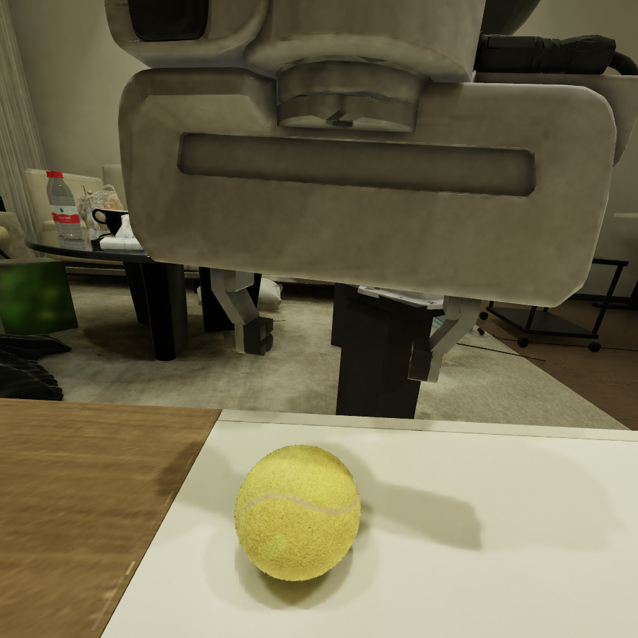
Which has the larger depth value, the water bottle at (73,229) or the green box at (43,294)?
green box

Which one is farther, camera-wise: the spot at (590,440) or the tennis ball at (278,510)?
spot at (590,440)

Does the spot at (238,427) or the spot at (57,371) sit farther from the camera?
spot at (57,371)

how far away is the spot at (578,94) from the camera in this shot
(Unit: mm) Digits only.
116

